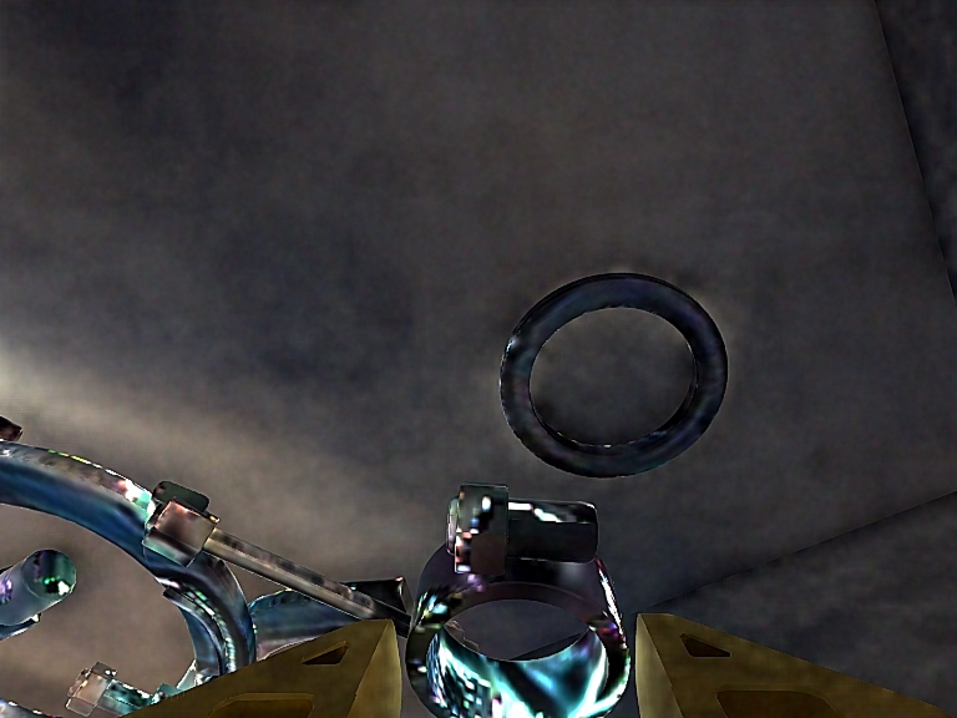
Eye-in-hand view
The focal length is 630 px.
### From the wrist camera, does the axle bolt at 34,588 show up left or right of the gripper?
left

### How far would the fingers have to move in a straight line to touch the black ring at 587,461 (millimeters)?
54

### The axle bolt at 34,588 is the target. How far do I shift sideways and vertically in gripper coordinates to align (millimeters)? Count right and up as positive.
(-109, -32)

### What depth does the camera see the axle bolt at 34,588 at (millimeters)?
143

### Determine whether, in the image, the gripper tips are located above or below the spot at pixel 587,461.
below

